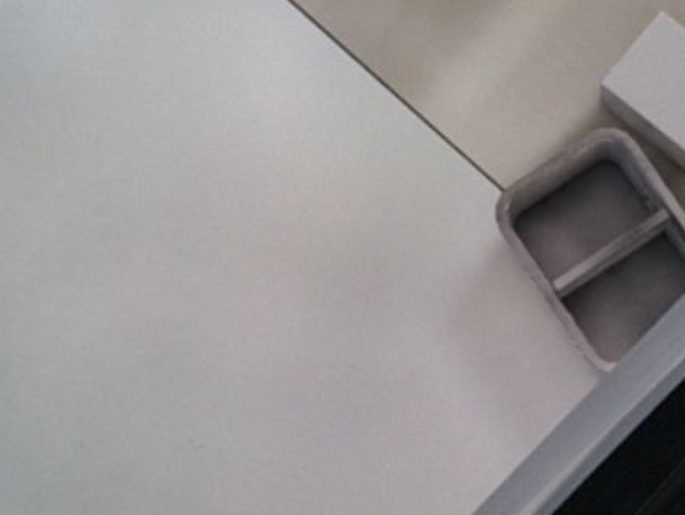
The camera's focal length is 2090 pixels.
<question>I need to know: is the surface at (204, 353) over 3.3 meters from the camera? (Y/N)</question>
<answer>N.</answer>
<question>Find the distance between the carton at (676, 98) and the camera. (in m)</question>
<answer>1.96 meters.</answer>
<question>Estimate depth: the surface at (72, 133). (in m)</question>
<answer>2.11 meters.</answer>
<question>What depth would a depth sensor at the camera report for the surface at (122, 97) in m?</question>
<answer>2.11 meters.</answer>
